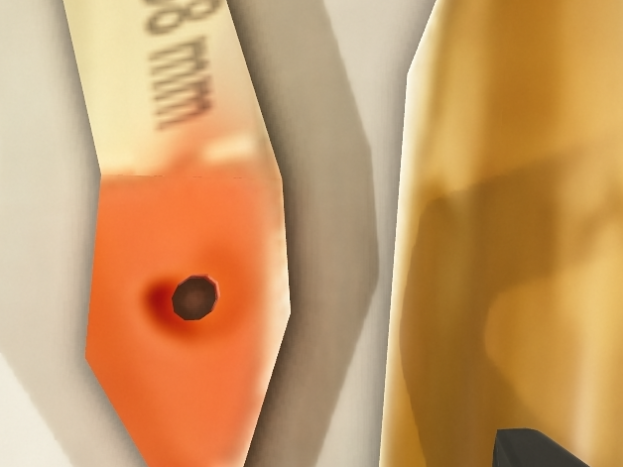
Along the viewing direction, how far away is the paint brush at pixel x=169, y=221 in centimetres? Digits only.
14
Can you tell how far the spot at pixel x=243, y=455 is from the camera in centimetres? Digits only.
14
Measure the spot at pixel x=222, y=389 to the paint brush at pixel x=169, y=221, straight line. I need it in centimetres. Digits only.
2
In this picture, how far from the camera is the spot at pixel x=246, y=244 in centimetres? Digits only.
15
